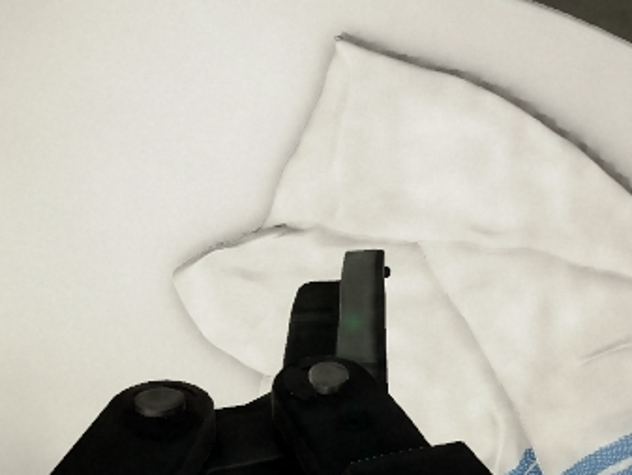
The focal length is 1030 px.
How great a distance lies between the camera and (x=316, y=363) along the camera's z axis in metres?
0.122

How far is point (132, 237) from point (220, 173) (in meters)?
0.057

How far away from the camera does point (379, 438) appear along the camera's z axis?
4.24 inches

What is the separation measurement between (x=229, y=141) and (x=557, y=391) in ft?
0.668

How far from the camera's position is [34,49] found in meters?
0.508

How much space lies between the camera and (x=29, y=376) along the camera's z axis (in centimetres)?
55.6

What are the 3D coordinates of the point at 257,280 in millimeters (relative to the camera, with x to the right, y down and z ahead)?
(-28, 21, 512)

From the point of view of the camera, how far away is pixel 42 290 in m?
0.542

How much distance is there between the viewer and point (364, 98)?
481mm

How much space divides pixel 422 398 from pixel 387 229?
0.294 feet

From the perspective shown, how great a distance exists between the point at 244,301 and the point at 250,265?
0.060 feet

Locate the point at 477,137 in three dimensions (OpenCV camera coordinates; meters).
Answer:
(0.076, -0.047, 0.478)

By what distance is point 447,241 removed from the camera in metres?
0.493

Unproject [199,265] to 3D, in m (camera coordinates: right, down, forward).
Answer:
(-0.057, 0.014, 0.514)

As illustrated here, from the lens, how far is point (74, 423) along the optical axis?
1.839 feet

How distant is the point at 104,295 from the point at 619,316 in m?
0.260

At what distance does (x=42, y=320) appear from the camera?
0.547 m

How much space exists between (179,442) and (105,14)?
421 millimetres
